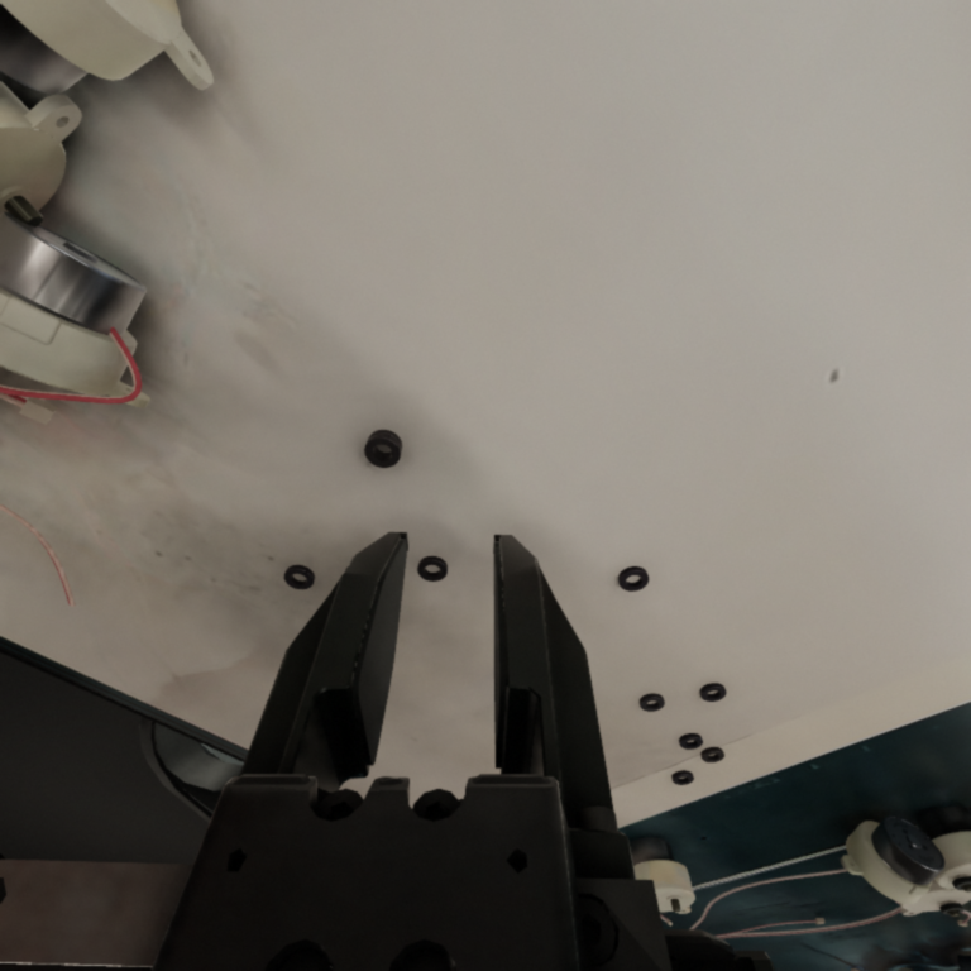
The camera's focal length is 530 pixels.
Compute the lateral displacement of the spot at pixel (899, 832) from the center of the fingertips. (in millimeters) I'd say 201 mm to the right.
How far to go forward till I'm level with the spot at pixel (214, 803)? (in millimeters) Still 53 mm.
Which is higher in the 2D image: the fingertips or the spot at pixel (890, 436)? In the 2D image, the spot at pixel (890, 436) appears higher than the fingertips.
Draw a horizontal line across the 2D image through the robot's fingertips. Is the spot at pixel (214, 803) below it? Yes.
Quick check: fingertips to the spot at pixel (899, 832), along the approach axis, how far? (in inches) It's 0.2 in.
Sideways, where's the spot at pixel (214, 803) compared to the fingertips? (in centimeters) Approximately 15.7 cm to the left.
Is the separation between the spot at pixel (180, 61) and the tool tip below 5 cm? no
